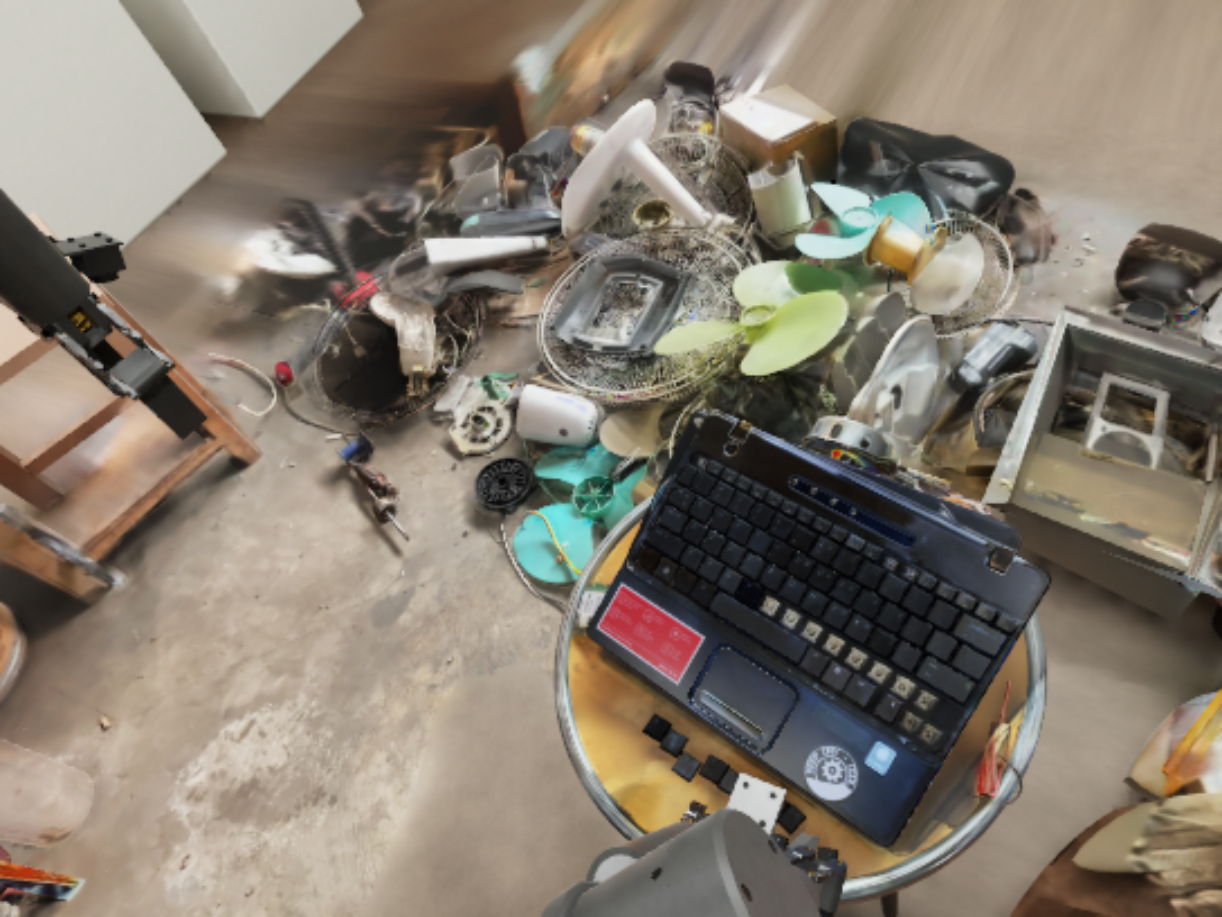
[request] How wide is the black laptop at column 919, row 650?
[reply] 0.27 m
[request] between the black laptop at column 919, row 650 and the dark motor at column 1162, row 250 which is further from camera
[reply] the dark motor
